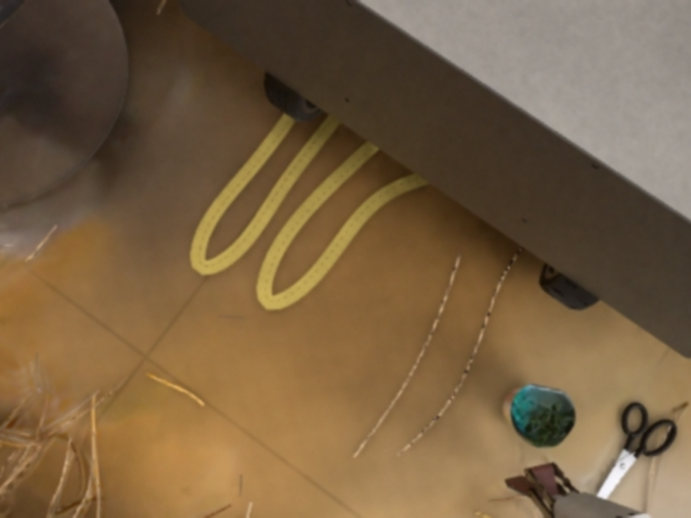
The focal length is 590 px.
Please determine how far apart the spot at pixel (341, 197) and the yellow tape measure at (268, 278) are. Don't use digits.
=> One hundred thirty-four millimetres
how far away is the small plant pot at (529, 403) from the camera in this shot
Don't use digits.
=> Six hundred thirty-three millimetres
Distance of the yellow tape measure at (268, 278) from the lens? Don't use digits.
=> Seven hundred thirteen millimetres
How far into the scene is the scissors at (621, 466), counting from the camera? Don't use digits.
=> Six hundred seventy-four millimetres
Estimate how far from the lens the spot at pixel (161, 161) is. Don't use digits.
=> Seven hundred forty millimetres
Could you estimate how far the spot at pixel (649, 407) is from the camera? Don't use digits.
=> Six hundred ninety-three millimetres
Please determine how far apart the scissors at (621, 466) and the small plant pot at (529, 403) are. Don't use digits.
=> One hundred fifty millimetres
